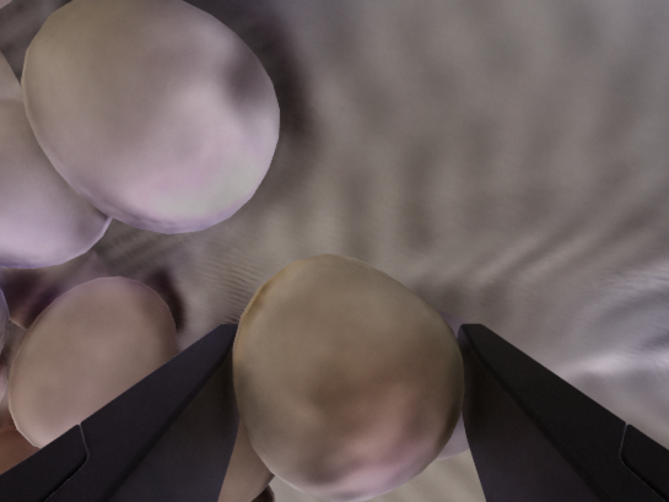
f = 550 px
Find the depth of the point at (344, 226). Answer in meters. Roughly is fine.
0.12 m
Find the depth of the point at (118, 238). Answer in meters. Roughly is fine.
0.15 m
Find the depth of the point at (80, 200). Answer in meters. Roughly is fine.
0.09 m
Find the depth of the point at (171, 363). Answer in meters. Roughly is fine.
0.08 m
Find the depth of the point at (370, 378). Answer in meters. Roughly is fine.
0.08 m
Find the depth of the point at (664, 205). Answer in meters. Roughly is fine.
0.09 m
